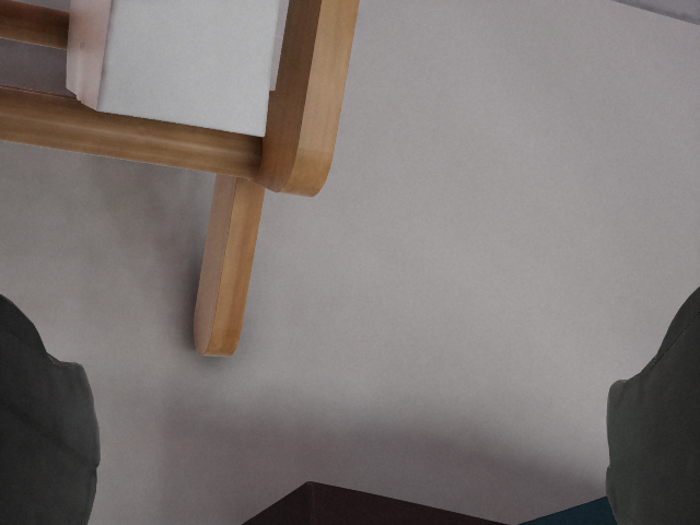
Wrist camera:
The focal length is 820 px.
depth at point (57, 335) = 294 millimeters.
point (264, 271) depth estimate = 345 millimeters.
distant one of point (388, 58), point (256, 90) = Point (388, 58).
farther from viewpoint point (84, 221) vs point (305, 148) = Point (84, 221).
